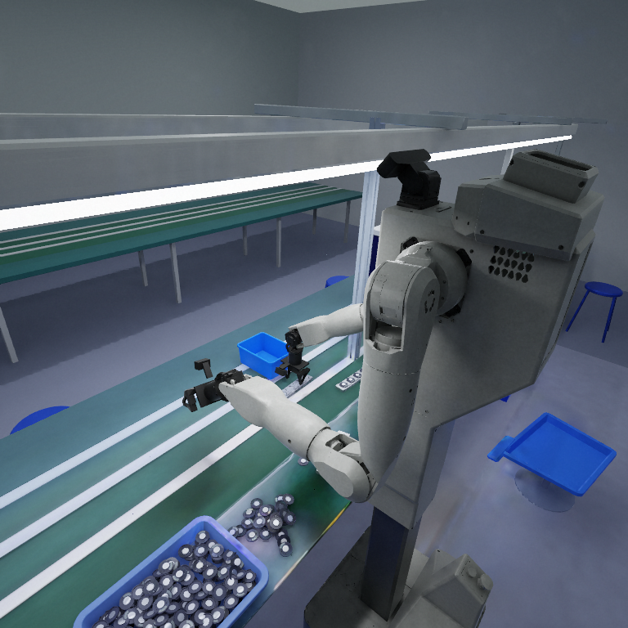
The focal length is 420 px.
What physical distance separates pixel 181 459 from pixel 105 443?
0.288 metres

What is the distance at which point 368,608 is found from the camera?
4.874ft

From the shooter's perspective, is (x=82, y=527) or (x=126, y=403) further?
(x=126, y=403)

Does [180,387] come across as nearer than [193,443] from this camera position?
No

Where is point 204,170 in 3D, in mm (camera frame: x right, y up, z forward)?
(-187, 246, 711)

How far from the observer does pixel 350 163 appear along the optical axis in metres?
1.034

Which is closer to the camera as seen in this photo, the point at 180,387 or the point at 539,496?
the point at 180,387

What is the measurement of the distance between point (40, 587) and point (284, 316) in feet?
5.223

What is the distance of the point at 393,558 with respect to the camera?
1311 mm

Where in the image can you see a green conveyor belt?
(142,486)

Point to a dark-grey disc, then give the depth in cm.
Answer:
(140, 604), 98.3 cm

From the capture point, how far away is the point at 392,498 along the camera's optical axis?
46.88 inches

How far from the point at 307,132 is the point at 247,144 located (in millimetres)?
193

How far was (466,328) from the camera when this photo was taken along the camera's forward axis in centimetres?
86.3

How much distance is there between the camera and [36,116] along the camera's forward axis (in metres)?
1.059

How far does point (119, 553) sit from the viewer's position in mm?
1114

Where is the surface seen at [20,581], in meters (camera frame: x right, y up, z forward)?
(-0.736, -0.671, 1.040)

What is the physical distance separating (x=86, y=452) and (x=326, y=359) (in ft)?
3.457

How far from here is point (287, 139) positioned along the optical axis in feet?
2.751
